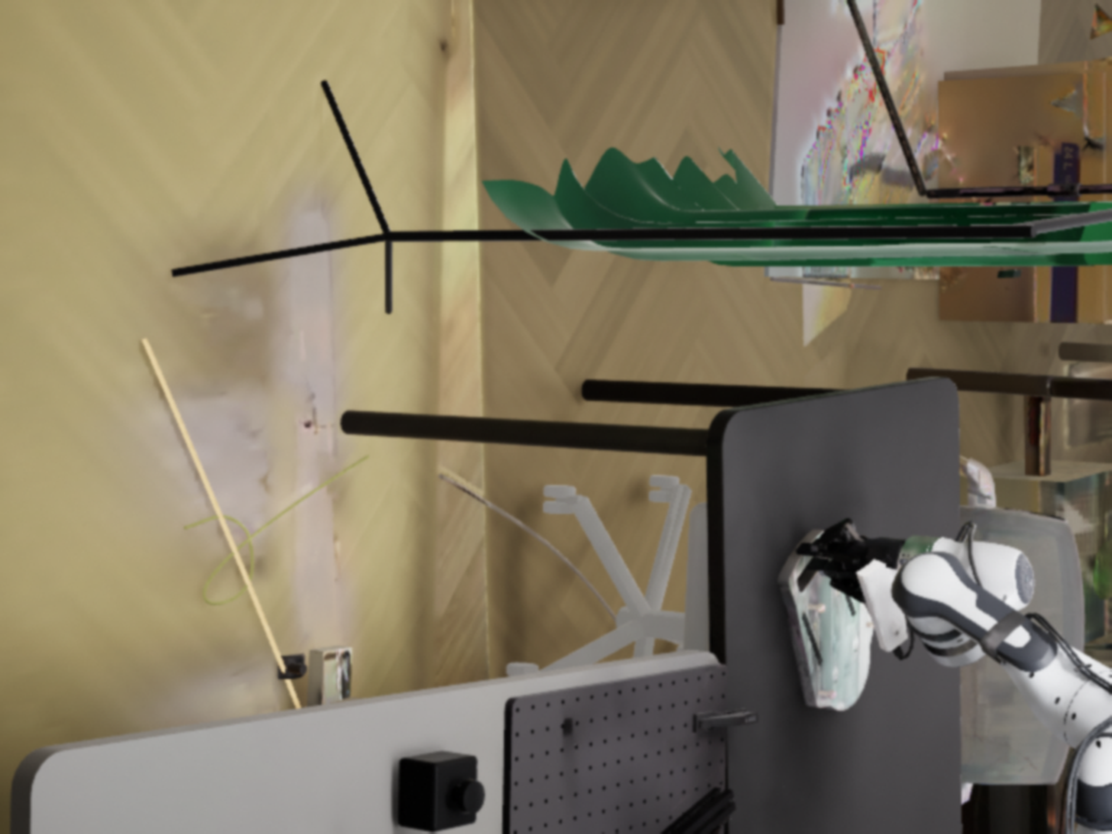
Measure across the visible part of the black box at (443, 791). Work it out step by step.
Actual size ≈ 10.0 cm
Endpoints: (398, 791), (485, 791)
Size in the image = 485 − 398 = 87 px
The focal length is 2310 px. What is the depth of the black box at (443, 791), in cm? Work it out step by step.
Distance from the camera = focal length × actual size / size in the image = 2310 × 10.0 / 87 = 265.5 cm
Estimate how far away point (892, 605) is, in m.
3.171
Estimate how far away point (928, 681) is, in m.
3.666
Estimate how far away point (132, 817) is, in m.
2.342
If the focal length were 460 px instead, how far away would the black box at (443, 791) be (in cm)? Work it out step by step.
Distance from the camera = focal length × actual size / size in the image = 460 × 10.0 / 87 = 52.9 cm
